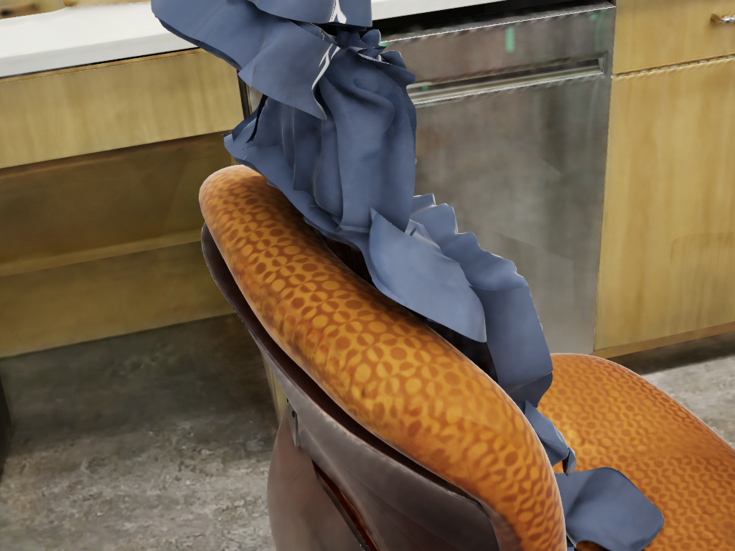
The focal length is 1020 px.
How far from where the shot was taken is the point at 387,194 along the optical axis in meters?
0.72

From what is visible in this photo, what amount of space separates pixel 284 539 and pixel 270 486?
84 millimetres

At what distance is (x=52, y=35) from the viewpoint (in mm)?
1506

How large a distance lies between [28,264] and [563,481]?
1.42 meters

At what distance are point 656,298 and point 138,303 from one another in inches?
44.94

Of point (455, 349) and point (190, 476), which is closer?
point (455, 349)

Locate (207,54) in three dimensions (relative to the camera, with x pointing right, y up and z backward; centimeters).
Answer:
(-24.1, 33.2, -152.9)

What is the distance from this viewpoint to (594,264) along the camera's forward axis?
188.2cm

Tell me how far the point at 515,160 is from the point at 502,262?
99.1 centimetres

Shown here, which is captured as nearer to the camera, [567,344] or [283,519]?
[283,519]

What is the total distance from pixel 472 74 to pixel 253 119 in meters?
0.81

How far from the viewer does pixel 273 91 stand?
64.9 cm

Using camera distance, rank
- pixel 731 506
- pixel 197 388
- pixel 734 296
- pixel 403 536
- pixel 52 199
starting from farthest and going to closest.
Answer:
pixel 197 388 > pixel 734 296 > pixel 52 199 > pixel 731 506 > pixel 403 536

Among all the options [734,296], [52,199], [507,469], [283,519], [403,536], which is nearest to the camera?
[507,469]

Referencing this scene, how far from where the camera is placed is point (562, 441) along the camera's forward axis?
0.84 meters

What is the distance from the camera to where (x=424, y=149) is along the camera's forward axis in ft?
5.48

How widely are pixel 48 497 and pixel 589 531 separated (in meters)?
1.18

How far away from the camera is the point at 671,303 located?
2.01 meters

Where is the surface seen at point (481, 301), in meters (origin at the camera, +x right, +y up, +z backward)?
(0.084, -0.019, -0.751)

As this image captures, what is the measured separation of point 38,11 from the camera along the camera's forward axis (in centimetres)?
178.9

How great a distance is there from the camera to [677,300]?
2.01m

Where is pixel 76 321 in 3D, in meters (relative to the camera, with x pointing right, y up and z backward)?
(-0.662, -0.104, -2.314)

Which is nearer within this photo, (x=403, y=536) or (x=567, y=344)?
(x=403, y=536)
